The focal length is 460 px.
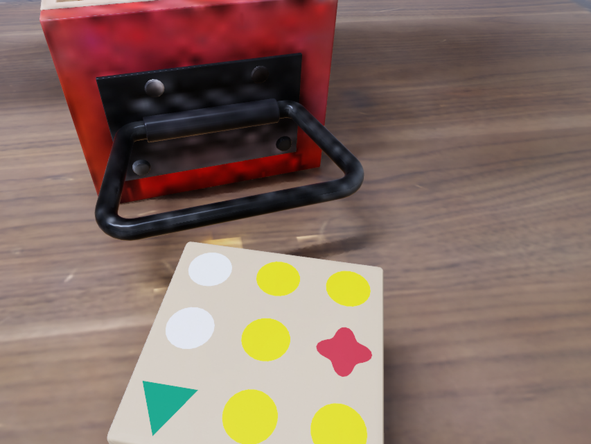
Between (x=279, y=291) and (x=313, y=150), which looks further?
(x=313, y=150)

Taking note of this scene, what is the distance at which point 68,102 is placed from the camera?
18.1 cm

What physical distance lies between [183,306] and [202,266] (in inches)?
0.54

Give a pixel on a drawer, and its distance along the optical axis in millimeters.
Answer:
[167,62], 183 millimeters

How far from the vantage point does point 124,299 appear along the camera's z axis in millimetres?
184

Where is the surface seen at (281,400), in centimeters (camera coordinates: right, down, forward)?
(-0.3, 3.8, 10.0)

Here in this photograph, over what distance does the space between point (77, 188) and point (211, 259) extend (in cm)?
13.7

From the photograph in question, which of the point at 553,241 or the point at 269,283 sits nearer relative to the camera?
the point at 269,283

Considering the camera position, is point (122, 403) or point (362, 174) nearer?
point (122, 403)

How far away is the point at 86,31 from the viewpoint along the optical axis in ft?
0.544

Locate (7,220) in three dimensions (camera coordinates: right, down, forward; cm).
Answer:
(-13.4, -0.1, 21.2)

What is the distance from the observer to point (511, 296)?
195 mm

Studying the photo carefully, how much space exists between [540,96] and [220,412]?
31.1 cm

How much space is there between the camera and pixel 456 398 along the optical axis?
0.162 m

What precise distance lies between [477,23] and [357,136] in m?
0.216

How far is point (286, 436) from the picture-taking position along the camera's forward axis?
94mm

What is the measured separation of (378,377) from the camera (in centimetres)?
10.5

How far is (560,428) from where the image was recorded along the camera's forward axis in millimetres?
157
